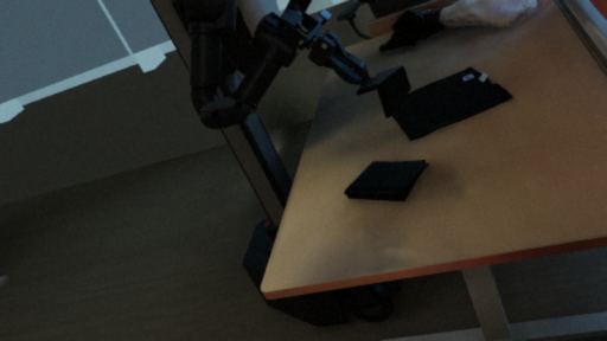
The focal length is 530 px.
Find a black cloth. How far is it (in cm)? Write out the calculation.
Location: (443, 102)
Opposite edges: (397, 122), (492, 82)
Size in the image = √((492 - 397)² + (122 - 82)²) = 103 px
Physical size ≈ 31.0 cm
Depth = focal length × physical size / size in the image = 530 × 31.0 / 103 = 159.5 cm
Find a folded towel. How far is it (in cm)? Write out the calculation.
Location: (388, 87)
Opposite edges: (373, 75), (405, 100)
Size in the image = √((405 - 373)² + (100 - 75)²) = 41 px
Physical size ≈ 10.8 cm
Depth = focal length × physical size / size in the image = 530 × 10.8 / 41 = 139.6 cm
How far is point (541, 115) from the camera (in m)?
1.408
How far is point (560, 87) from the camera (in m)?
1.484
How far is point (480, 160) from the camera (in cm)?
135.2
